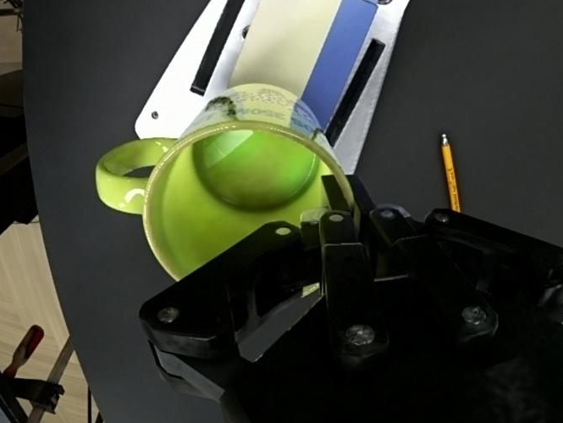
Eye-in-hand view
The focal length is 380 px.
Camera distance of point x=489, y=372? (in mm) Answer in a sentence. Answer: Its depth is about 41 mm.
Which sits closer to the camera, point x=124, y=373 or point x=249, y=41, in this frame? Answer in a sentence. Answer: I'd say point x=249, y=41.
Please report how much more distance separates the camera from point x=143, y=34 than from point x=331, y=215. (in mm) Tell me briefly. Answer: by 143 mm
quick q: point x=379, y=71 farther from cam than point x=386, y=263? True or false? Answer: True.
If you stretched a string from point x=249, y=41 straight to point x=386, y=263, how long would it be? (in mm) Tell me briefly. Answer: Estimated: 169 mm.
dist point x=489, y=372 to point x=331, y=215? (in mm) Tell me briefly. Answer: About 89 mm apart.
